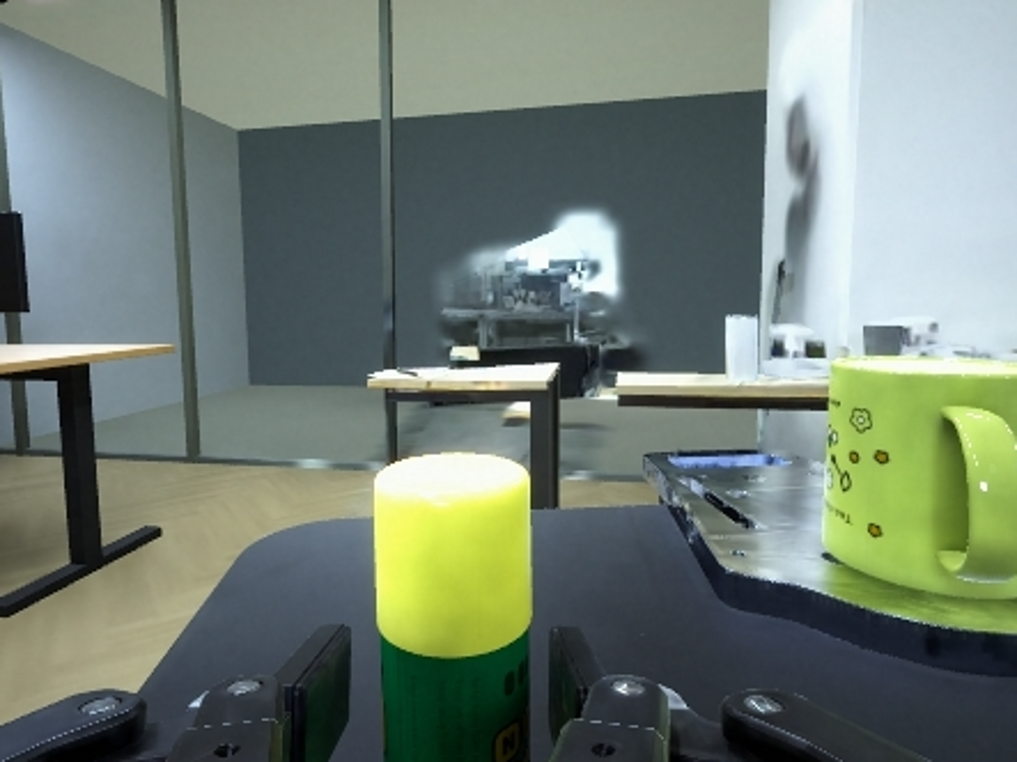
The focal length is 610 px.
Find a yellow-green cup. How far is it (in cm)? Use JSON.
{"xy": [930, 485], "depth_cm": 25.8}
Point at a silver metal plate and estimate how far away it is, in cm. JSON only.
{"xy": [728, 522], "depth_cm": 35.0}
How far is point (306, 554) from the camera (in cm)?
35.7
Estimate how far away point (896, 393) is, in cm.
26.5
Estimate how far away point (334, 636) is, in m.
0.127
